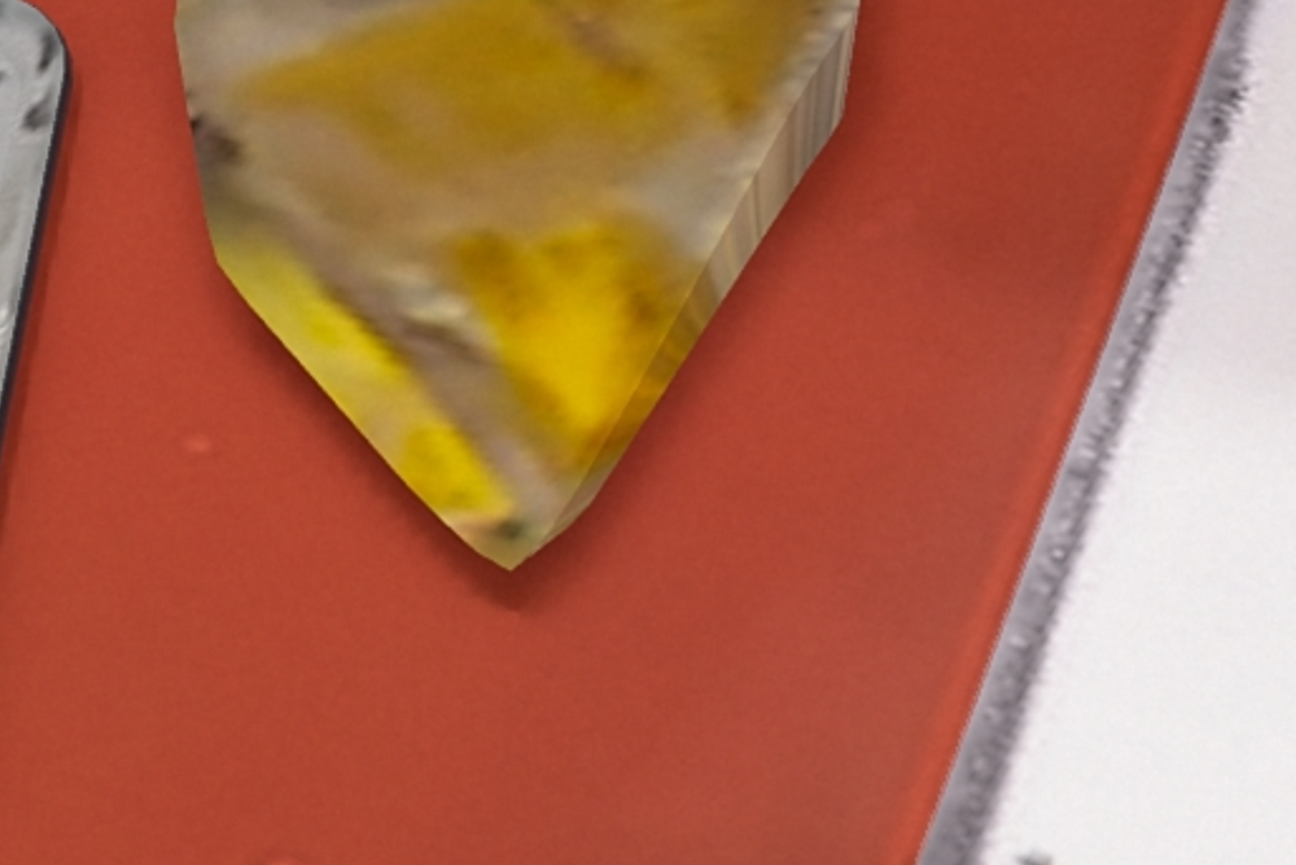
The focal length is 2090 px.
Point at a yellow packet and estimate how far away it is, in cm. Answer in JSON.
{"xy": [566, 152], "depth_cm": 13.0}
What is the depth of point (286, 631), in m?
0.12
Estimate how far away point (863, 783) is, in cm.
11.6
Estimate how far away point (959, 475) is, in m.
0.13
